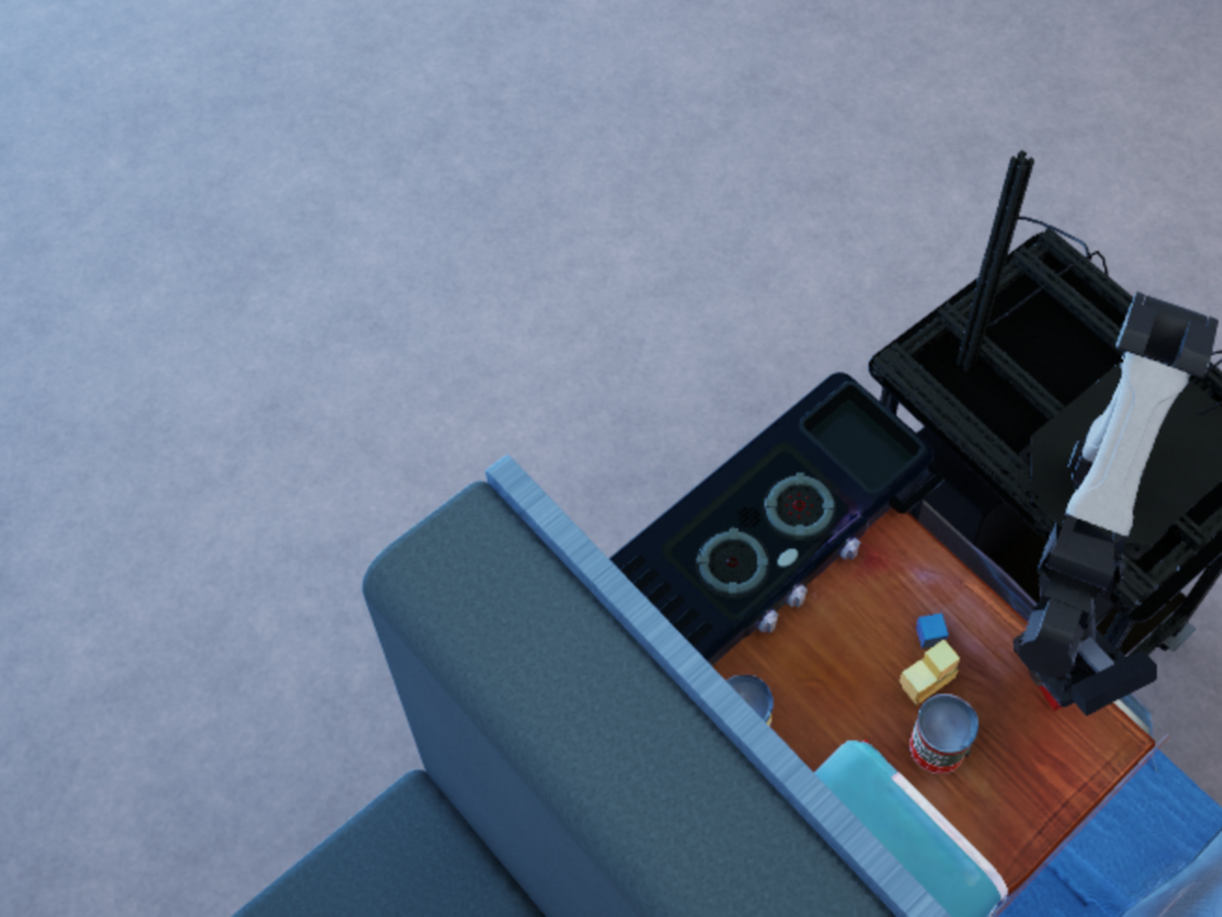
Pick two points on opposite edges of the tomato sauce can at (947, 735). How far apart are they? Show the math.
Physical span ≈ 6.5 cm
Opposite edges: (915, 722), (970, 745)
Span in the image = √((970 - 915)² + (745 - 722)²) = 60 px
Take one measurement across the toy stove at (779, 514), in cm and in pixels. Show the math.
Physical span ≈ 18.4 cm
Opposite edges: (731, 456), (824, 568)
Span in the image = √((824 - 731)² + (568 - 456)²) = 146 px
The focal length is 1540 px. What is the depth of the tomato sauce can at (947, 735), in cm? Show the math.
Depth = focal length · physical span / span in the image = 1540 · 6.5 / 60 = 166.8 cm
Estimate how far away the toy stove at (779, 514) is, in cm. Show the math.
Depth = focal length · physical span / span in the image = 1540 · 18.4 / 146 = 194.1 cm
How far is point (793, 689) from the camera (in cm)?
182.4
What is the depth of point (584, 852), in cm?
147.0
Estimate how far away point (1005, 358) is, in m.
2.06
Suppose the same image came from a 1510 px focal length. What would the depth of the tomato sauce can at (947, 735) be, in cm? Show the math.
Depth = focal length · physical span / span in the image = 1510 · 6.5 / 60 = 163.6 cm
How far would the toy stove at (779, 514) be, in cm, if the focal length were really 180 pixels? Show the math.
Depth = focal length · physical span / span in the image = 180 · 18.4 / 146 = 22.7 cm
